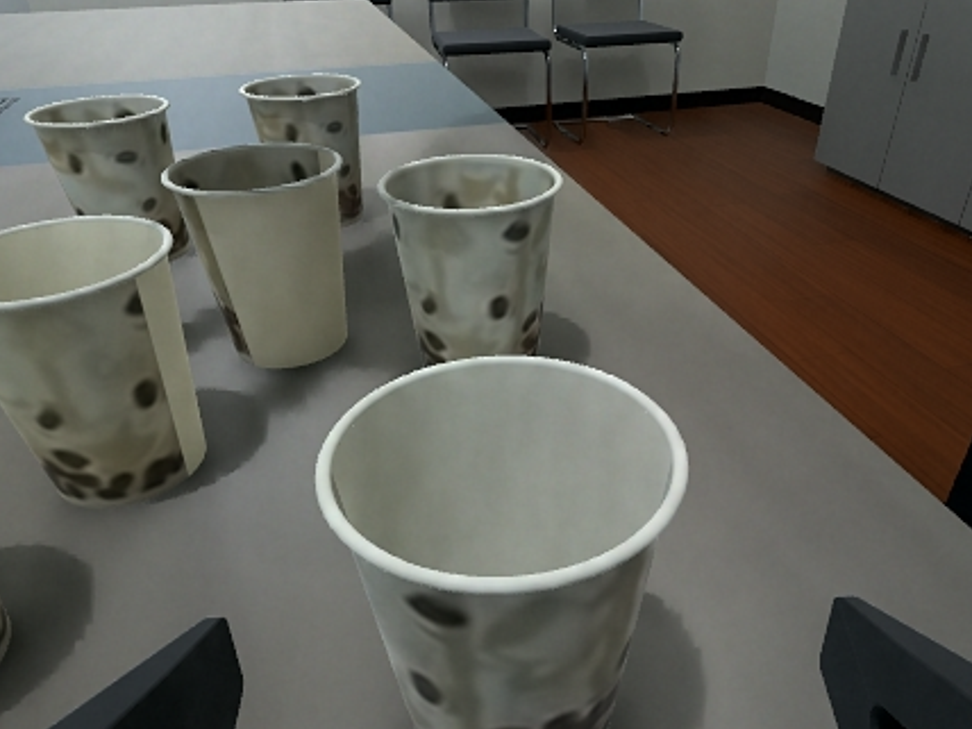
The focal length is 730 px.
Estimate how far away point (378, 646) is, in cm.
22.3
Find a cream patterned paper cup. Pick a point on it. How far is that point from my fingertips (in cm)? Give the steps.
Where the fingertips would meet: pixel (533, 639), depth ~ 10.7 cm
Cream patterned paper cup: pixel (71, 328), depth ~ 23.0 cm
Forward = object depth - fingertip depth = 23.0 - 10.7 = 12.3 cm
Right of the fingertips ~ -14.4 cm
Down from the fingertips ~ -6.0 cm
Straight-line distance = sqrt(forward**2 + right**2 + down**2) = sqrt(12.3**2 + (-14.4)**2 + (-6.0)**2) = 19.9 cm
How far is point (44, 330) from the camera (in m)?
0.227
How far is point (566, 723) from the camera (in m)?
0.165
